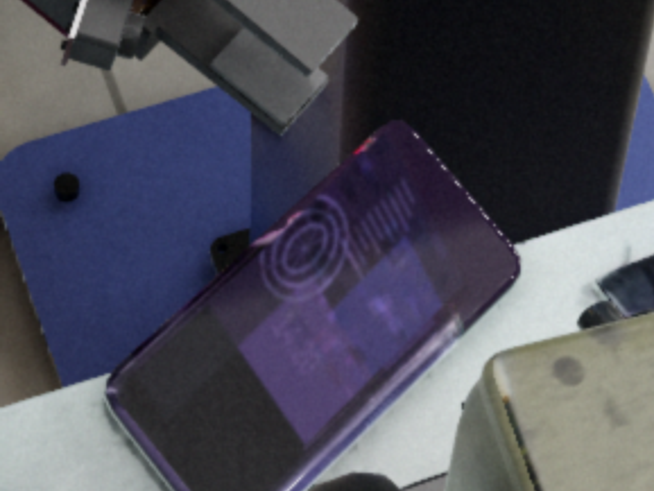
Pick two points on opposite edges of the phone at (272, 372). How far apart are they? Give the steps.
Actual size ≈ 15.6 cm
Edges: (161, 474), (469, 194)
Size in the image = √((469 - 161)² + (474 - 194)²) = 416 px
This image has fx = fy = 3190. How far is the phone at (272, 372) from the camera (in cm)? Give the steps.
Depth = focal length × actual size / size in the image = 3190 × 15.6 / 416 = 119.6 cm
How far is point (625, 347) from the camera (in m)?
0.887
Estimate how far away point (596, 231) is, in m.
1.208
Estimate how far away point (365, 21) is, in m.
1.473
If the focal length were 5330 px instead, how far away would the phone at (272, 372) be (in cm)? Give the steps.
Depth = focal length × actual size / size in the image = 5330 × 15.6 / 416 = 199.9 cm
